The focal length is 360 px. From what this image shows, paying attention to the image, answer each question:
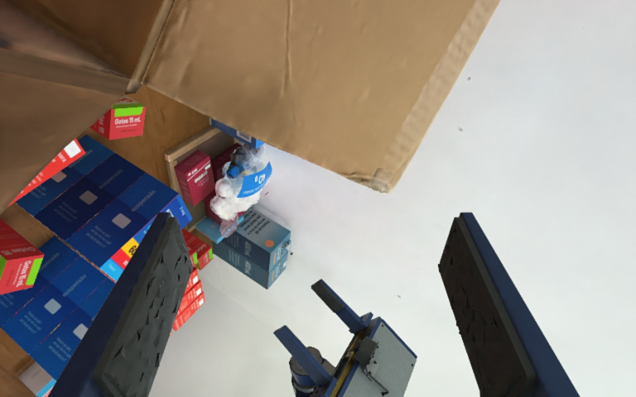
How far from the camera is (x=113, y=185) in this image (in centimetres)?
39.0

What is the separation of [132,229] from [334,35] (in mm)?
302

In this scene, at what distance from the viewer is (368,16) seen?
160mm

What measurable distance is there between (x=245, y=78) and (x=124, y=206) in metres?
0.298

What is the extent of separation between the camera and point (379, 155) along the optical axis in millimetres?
203

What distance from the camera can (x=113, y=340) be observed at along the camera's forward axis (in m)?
0.080

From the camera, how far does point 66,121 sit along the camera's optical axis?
4.71 inches

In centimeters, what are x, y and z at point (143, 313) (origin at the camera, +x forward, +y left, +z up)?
(9.1, 4.5, -3.0)

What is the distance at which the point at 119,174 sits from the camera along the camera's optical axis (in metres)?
0.398

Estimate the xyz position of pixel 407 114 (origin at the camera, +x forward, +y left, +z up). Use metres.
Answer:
(0.202, -0.051, 0.047)

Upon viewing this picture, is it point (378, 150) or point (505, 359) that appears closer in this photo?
point (505, 359)

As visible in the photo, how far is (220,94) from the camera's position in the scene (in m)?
0.139

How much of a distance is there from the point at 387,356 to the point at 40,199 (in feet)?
1.520

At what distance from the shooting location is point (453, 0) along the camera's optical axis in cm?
18.5

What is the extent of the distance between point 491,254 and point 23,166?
0.159m

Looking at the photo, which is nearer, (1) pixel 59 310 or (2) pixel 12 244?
(2) pixel 12 244

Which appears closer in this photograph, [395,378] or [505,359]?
[505,359]
